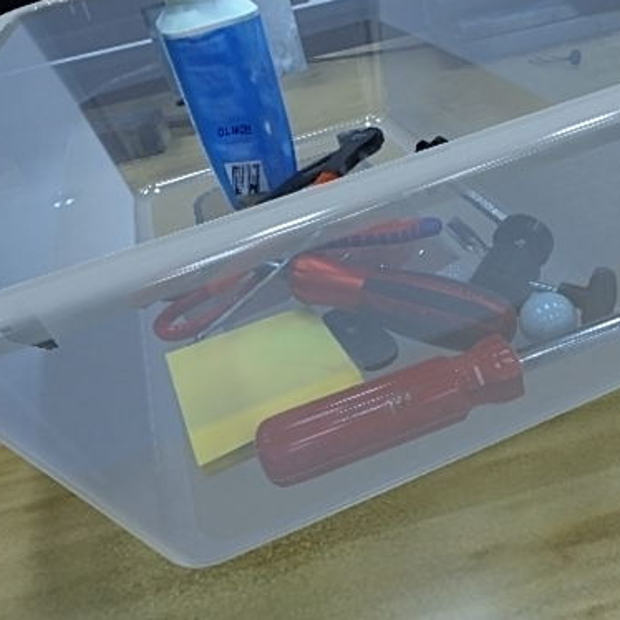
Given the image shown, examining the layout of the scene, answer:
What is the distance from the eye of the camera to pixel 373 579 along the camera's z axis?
0.198 metres

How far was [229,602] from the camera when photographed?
0.677 ft

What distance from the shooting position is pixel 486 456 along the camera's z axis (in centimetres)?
22.2

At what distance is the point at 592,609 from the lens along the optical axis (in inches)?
6.75

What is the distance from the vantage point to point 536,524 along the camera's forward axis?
196 mm

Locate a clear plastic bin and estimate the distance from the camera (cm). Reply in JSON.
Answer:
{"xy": [576, 272], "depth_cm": 16.4}

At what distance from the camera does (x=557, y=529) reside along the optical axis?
0.632ft

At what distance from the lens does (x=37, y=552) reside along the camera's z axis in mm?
244
